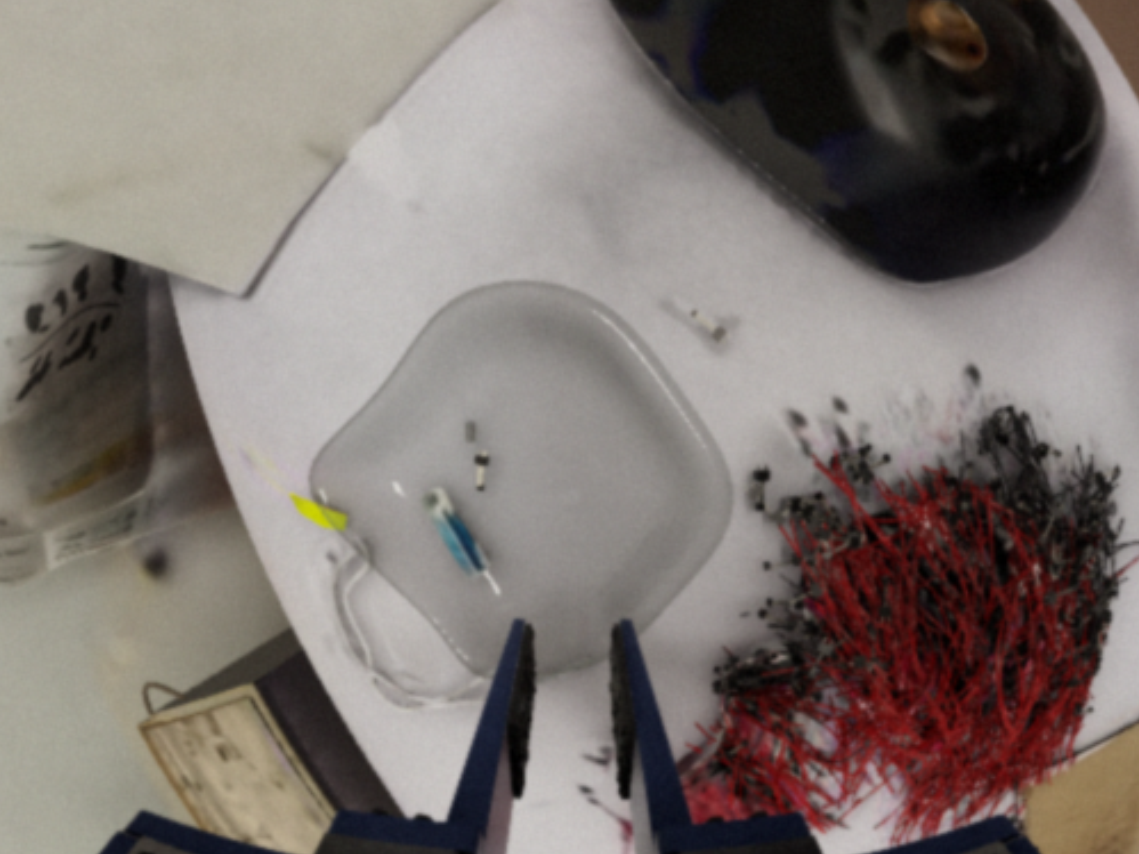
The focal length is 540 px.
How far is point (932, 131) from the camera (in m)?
0.124
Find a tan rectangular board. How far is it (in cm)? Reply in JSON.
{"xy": [1092, 795], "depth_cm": 19.6}
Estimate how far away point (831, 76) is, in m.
0.127
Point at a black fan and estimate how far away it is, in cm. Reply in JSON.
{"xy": [863, 37], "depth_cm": 11.6}
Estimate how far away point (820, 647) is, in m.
0.203
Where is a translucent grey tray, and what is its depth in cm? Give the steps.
Position in the image: (640, 524)
Endpoints: (408, 349), (659, 614)
Apparent span = sqrt((659 - 408)^2 + (614 - 349)^2) = 365 px
Real span ≈ 15.0 cm
Depth = focal length * real span / apparent span = 540 * 15.0 / 365 = 22.2 cm
